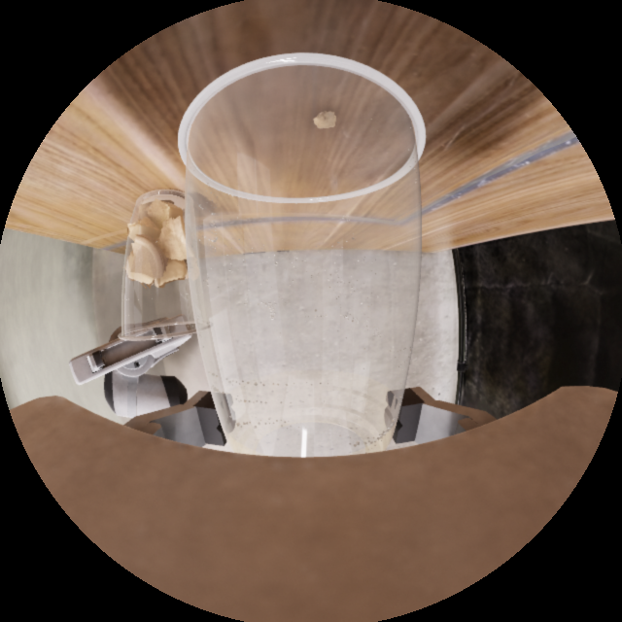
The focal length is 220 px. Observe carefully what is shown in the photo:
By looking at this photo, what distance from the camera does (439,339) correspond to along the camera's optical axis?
0.579 m

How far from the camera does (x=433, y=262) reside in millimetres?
552

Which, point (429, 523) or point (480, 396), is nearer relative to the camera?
point (429, 523)

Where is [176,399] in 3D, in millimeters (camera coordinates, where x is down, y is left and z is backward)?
(172, 260, -343)

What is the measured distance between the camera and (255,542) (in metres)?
0.016

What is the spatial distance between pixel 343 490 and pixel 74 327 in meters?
0.876

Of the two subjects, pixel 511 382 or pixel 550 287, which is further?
pixel 511 382

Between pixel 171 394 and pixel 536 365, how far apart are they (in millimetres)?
727

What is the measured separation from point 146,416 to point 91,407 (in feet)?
2.897

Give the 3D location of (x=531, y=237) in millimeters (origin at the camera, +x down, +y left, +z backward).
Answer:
(-143, -429, -254)

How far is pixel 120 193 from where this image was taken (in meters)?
0.117

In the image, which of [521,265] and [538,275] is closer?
[538,275]

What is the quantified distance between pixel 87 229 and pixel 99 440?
0.924 ft

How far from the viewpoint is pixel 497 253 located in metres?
0.359

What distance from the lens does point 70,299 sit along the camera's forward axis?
1.327 ft

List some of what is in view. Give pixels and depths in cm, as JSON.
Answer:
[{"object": "clear cup", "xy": [275, 300], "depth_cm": 3.8}]

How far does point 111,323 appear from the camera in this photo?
442 mm

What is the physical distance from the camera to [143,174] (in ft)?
0.347
